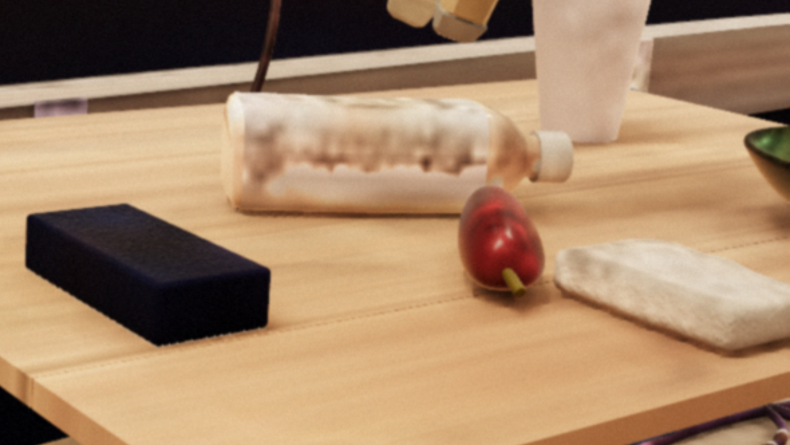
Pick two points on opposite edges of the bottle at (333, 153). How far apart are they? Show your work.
Real size: about 18.9 cm
Edges: (221, 150), (539, 159)
Apparent size = sqrt((539 - 221)^2 + (159 - 150)^2) = 318 px
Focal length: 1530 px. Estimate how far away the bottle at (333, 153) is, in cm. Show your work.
Depth = focal length * real size / apparent size = 1530 * 18.9 / 318 = 90.9 cm
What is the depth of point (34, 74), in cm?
140.2
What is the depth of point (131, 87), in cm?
132.8
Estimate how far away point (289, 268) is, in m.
0.775
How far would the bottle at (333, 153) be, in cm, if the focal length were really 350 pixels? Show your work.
Depth = focal length * real size / apparent size = 350 * 18.9 / 318 = 20.8 cm
